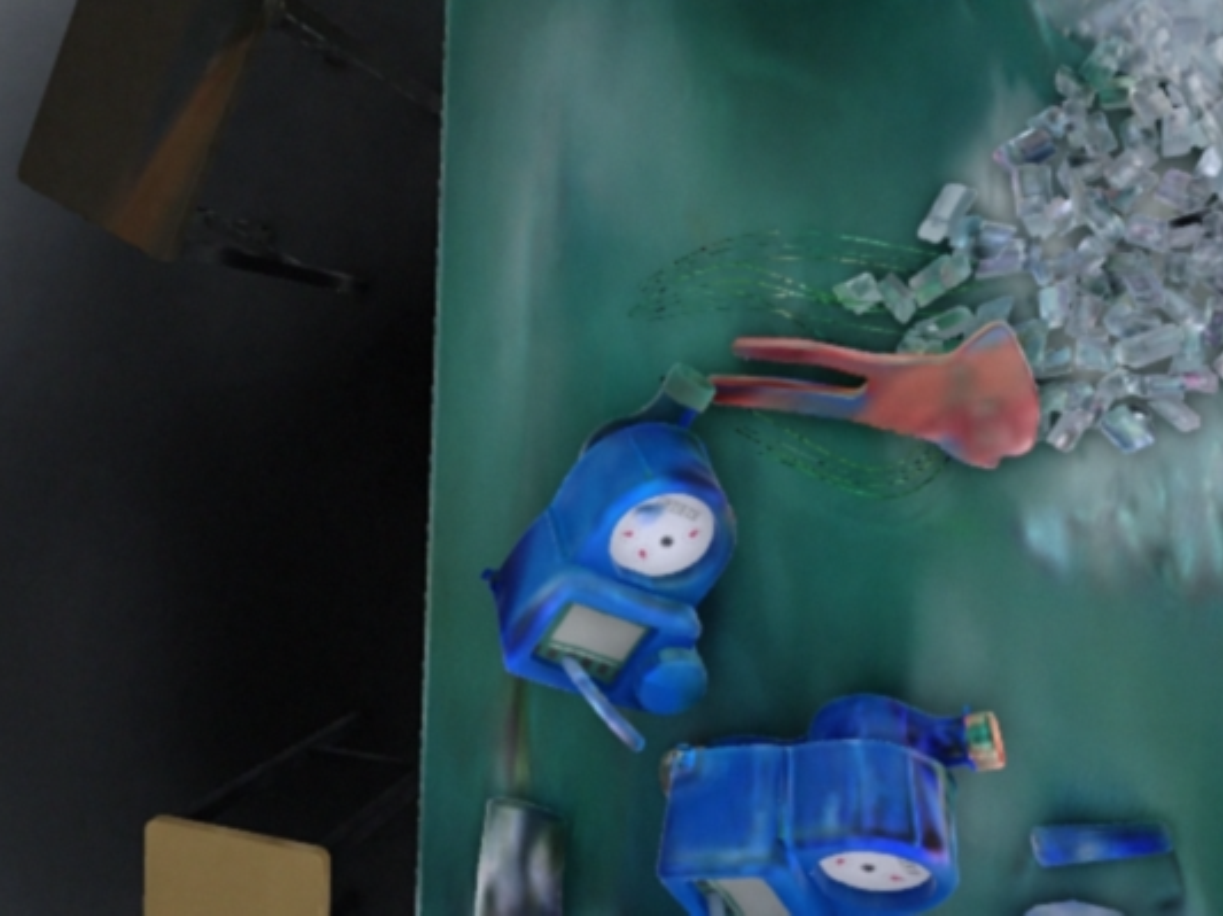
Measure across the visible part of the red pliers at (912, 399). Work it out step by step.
Actual size ~ 14.6 cm
Edges: (766, 410), (1036, 390)
Size in the image = sqrt((1036 - 766)**2 + (410 - 390)**2) = 271 px
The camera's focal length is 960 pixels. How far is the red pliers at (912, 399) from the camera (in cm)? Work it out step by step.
Depth = focal length * actual size / size in the image = 960 * 14.6 / 271 = 51.7 cm
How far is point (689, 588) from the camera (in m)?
0.538
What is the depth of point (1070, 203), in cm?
53.0
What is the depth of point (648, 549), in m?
0.534
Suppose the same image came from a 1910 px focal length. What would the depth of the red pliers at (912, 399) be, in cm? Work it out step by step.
Depth = focal length * actual size / size in the image = 1910 * 14.6 / 271 = 102.9 cm
